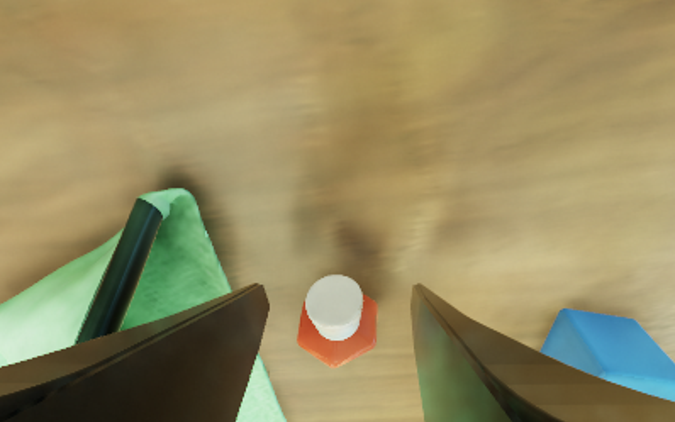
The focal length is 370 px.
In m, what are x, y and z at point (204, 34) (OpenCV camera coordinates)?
(-0.035, -0.047, 0.102)

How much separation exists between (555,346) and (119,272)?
0.142 meters

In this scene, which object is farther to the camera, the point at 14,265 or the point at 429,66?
the point at 14,265

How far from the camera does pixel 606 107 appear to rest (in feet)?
0.317

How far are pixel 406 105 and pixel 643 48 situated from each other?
0.065 m

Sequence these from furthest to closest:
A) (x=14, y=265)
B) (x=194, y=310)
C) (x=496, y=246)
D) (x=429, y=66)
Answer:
(x=14, y=265) → (x=496, y=246) → (x=429, y=66) → (x=194, y=310)

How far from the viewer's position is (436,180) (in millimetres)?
112

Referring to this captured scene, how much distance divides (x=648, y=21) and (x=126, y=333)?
0.137 metres

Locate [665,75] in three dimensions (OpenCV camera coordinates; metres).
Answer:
(0.091, -0.038, 0.091)

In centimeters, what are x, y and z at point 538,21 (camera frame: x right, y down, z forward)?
(5.3, -5.0, 9.0)

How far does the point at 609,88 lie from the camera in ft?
0.310

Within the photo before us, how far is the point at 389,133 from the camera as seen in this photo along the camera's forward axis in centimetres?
10.7

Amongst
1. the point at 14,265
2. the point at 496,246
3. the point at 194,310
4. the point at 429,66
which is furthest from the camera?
the point at 14,265

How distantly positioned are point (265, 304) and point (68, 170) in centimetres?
7.5

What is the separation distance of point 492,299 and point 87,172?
142 millimetres

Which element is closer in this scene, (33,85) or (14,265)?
(33,85)

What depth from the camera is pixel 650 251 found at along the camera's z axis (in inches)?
4.48

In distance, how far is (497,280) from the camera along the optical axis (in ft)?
0.410

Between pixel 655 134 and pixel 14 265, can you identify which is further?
pixel 14 265

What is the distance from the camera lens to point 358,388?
15.5 centimetres

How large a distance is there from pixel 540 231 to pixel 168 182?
12.2cm

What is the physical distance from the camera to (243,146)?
0.375 feet

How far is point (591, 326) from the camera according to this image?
11.8 cm
